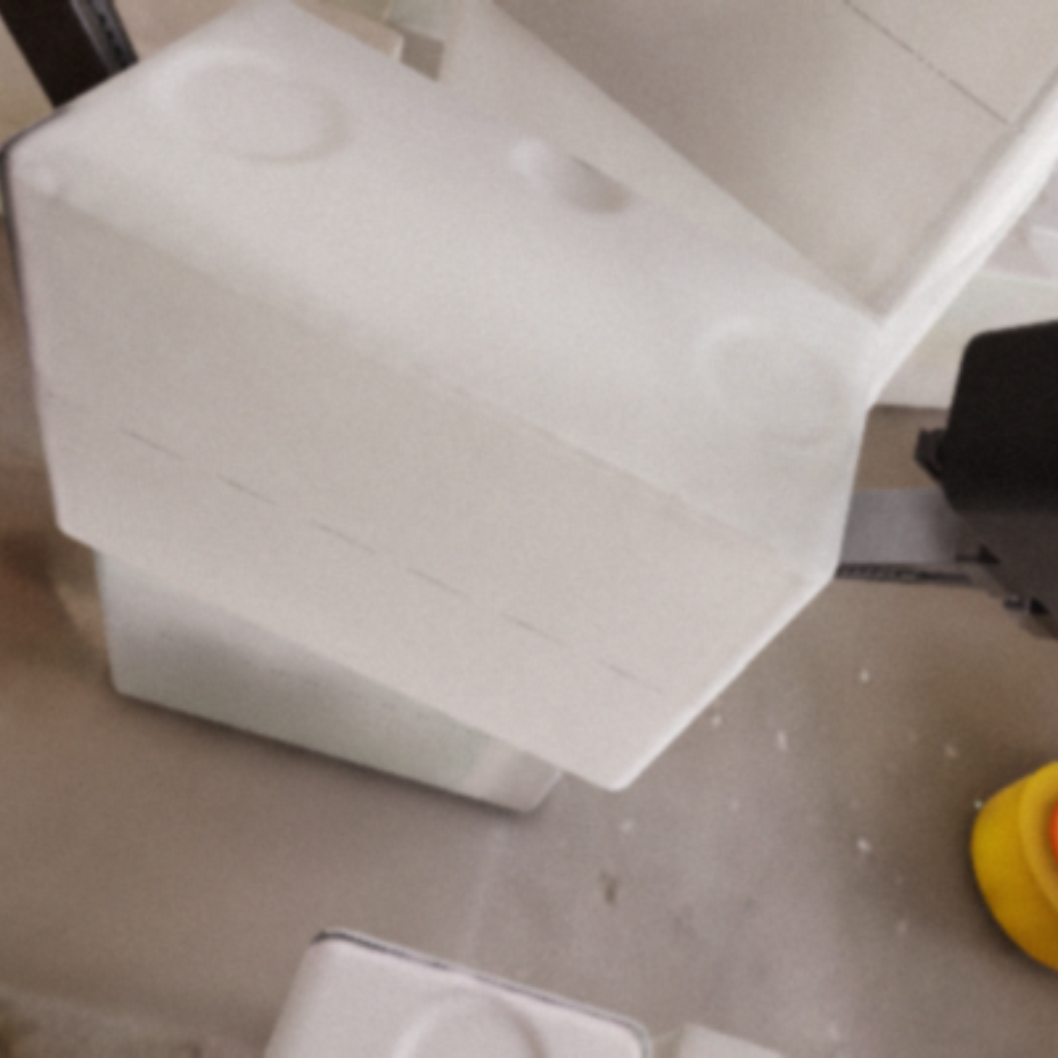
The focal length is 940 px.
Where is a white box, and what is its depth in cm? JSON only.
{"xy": [374, 628], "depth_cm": 30.8}
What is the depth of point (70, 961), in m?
0.397
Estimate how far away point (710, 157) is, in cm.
33.7
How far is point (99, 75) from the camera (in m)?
0.260
